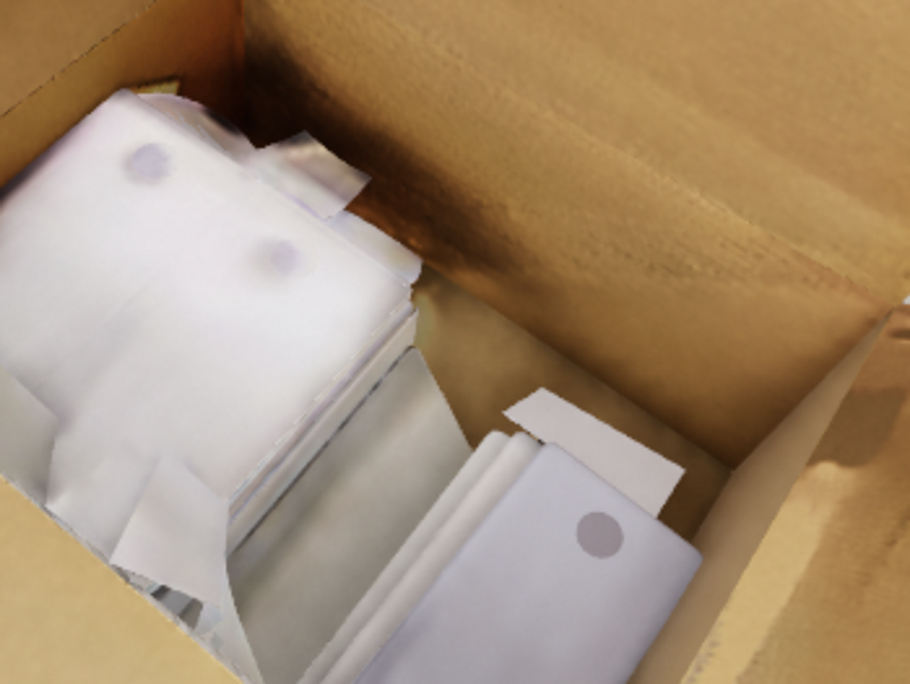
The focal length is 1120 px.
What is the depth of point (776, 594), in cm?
32.7
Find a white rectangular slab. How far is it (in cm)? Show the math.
Pixel: (245, 331)
Opposite edges: (132, 299), (280, 447)
Size in the image = √((280 - 132)² + (447 - 299)²) = 209 px
Physical size ≈ 8.1 cm
Depth = focal length · physical size / size in the image = 1120 · 8.1 / 209 = 43.4 cm
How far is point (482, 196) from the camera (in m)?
0.501
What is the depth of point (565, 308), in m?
0.518
